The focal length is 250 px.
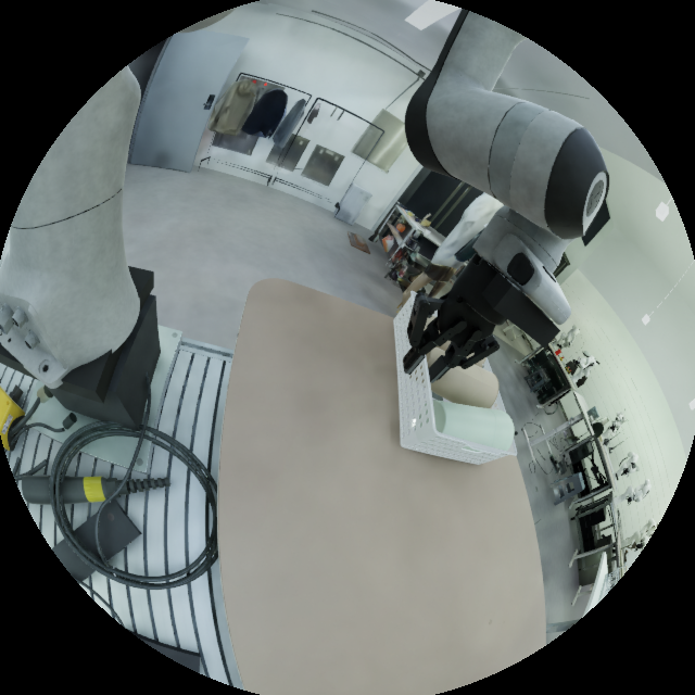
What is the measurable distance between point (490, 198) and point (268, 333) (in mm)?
2039

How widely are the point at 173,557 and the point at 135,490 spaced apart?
10.4 centimetres

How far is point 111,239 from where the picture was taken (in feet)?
0.384

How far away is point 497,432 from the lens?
30.9 cm

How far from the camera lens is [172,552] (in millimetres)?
186

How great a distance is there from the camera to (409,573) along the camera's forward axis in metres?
0.194

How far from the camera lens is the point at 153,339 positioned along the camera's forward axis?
27.6 cm

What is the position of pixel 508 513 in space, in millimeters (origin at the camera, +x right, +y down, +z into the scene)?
(309, 317, 326)

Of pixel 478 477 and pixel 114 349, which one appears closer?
pixel 114 349

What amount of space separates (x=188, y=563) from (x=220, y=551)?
17.1 cm

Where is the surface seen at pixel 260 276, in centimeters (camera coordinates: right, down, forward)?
(-67.8, -55.2, 178.0)

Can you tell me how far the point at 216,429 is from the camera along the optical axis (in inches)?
13.20

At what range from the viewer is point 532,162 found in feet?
0.286

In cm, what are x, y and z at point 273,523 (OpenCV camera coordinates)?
(-6.8, 16.0, 17.7)

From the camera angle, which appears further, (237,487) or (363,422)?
(363,422)

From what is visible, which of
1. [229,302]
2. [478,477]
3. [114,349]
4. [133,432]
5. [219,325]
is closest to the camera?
[114,349]

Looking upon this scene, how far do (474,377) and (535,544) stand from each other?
441 millimetres

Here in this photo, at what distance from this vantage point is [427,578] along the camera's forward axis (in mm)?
196

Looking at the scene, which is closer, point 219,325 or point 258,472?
point 258,472

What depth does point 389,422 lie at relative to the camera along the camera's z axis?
1.064 feet

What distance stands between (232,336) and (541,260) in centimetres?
145.5

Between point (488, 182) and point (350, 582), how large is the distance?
1.214ft

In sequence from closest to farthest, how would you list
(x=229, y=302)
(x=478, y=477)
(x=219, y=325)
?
(x=478, y=477), (x=219, y=325), (x=229, y=302)
